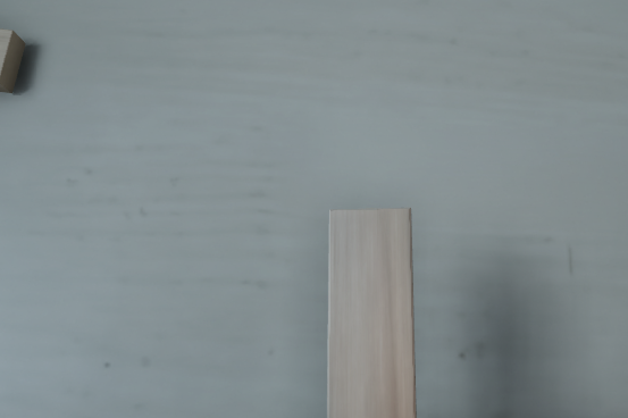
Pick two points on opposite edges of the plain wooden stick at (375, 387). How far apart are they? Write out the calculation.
Real span ≈ 1.7 cm
Endpoints: (327, 387), (415, 387)
Apparent span = 415 − 327 = 88 px
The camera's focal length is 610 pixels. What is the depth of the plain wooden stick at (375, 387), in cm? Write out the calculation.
Distance from the camera = focal length × real span ÷ apparent span = 610 × 1.7 ÷ 88 = 11.8 cm
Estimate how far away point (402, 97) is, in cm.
18.9
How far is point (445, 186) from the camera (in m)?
0.182
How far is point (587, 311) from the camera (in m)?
0.172
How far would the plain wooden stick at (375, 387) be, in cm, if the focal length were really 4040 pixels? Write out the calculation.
Distance from the camera = focal length × real span ÷ apparent span = 4040 × 1.7 ÷ 88 = 78.0 cm
